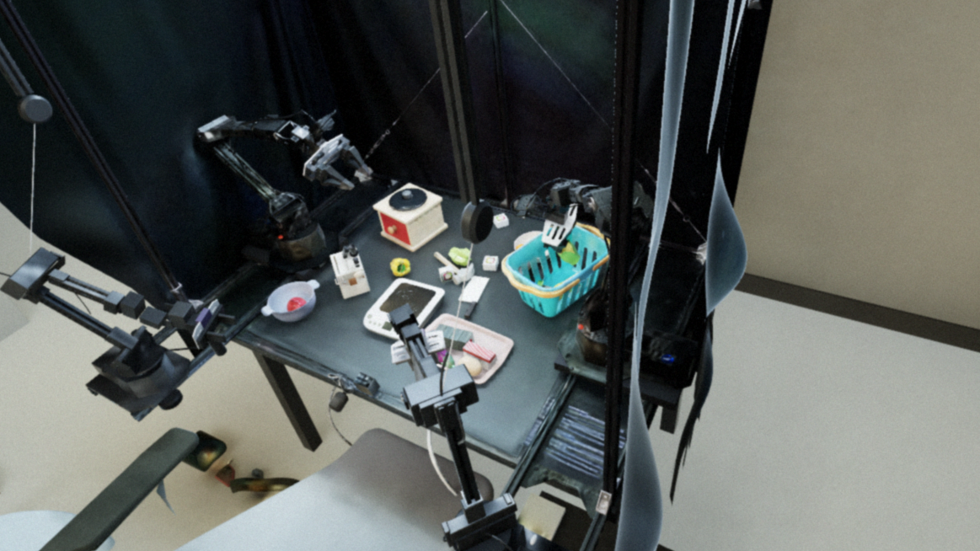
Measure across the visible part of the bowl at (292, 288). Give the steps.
Real size ≈ 12.6 cm
Edge pixels: (267, 304), (315, 299)
Size in the image = √((315 - 267)² + (304 - 299)²) = 48 px
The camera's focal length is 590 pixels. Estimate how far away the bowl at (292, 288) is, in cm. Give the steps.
Distance = focal length × real size / size in the image = 590 × 12.6 / 48 = 154.9 cm
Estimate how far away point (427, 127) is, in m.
1.811
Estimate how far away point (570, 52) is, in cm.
142.7
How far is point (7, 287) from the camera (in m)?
1.157
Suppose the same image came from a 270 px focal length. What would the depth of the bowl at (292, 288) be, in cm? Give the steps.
Distance = focal length × real size / size in the image = 270 × 12.6 / 48 = 70.9 cm
